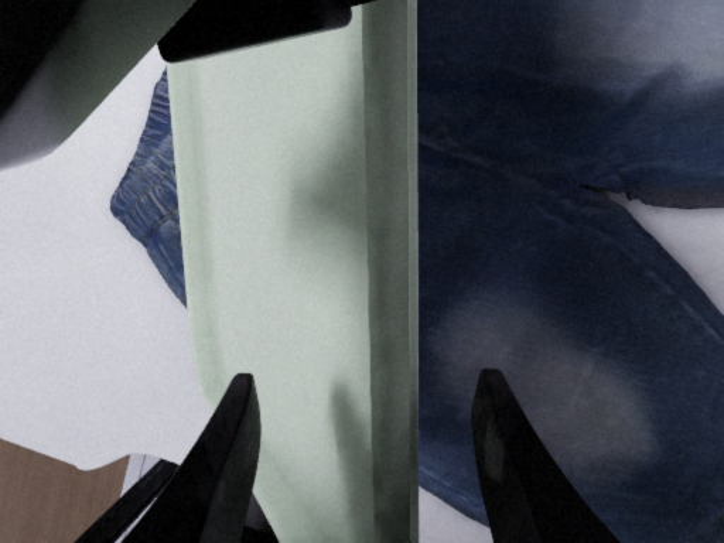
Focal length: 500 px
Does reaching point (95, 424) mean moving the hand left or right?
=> left
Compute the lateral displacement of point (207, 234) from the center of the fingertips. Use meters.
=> 0.102 left
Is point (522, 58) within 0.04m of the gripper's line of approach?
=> no
